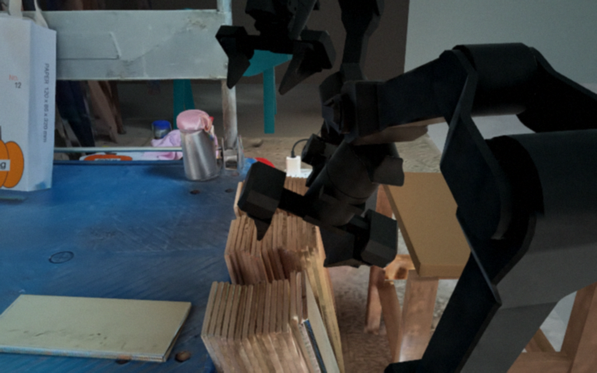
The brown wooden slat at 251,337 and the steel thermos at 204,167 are 60 cm apart.
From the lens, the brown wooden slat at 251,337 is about 61 cm away.
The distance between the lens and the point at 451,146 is 26 cm.
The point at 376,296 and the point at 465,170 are 72 cm apart.
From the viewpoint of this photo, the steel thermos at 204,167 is 115 cm away.
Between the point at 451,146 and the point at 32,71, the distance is 100 cm.
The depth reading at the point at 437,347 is 35 cm.
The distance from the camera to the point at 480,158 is 23 cm.
